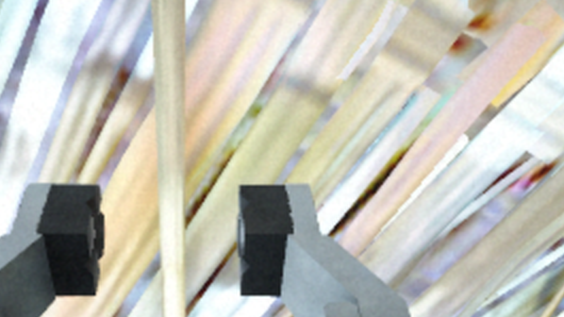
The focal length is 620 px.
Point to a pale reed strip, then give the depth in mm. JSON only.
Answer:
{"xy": [167, 45], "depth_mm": 150}

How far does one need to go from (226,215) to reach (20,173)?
63 millimetres

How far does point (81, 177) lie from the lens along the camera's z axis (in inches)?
6.98

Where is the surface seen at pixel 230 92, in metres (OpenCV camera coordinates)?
(-0.014, -0.018, 0.170)

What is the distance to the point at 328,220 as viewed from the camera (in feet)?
0.666

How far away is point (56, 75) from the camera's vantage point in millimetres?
153

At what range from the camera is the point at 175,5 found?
5.67 inches

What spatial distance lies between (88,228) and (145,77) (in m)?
0.059

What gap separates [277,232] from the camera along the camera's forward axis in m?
0.116

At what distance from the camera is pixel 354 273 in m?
0.109

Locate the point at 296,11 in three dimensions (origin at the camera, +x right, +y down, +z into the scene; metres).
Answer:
(0.003, -0.037, 0.160)

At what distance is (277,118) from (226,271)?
0.204ft

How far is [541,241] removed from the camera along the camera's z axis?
0.705 ft

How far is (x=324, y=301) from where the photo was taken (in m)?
0.112
